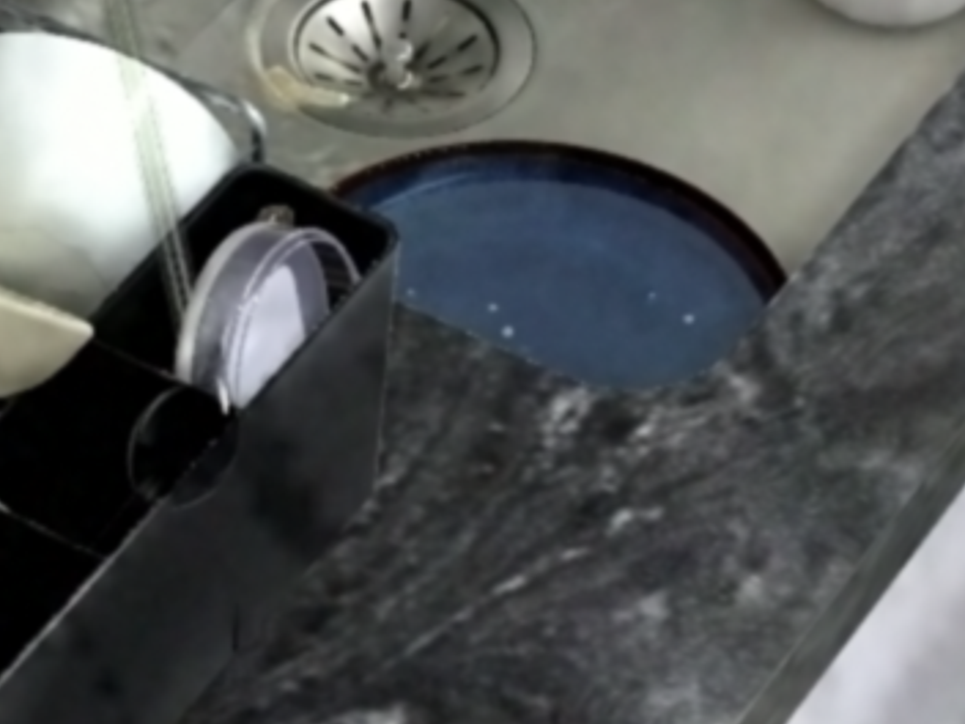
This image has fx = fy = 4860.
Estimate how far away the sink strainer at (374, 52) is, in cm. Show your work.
Real span ~ 8.3 cm
Opposite edges: (296, 52), (495, 52)
Apparent span = 495 - 296 = 199 px
Depth = focal length * real span / apparent span = 4860 * 8.3 / 199 = 202.7 cm
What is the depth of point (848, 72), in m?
2.020
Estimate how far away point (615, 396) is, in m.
1.676
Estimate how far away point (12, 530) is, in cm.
141.0
